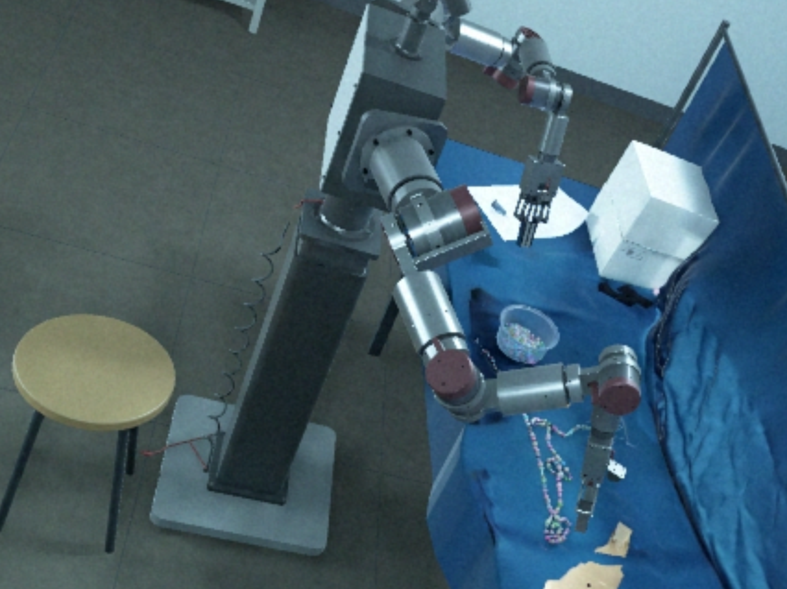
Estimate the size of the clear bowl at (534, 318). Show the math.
Real size ~ 13.7 cm
Edges: (502, 312), (544, 354)
Size in pixels = sqrt((544 - 502)**2 + (354 - 312)**2) = 59 px
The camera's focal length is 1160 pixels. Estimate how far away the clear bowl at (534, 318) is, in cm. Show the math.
Depth = focal length * real size / size in pixels = 1160 * 13.7 / 59 = 269.4 cm
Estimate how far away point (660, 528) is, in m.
2.38
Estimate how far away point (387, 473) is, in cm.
319.0
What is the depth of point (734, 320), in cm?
257.2
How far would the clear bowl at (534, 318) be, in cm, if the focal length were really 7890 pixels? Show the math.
Depth = focal length * real size / size in pixels = 7890 * 13.7 / 59 = 1832.1 cm
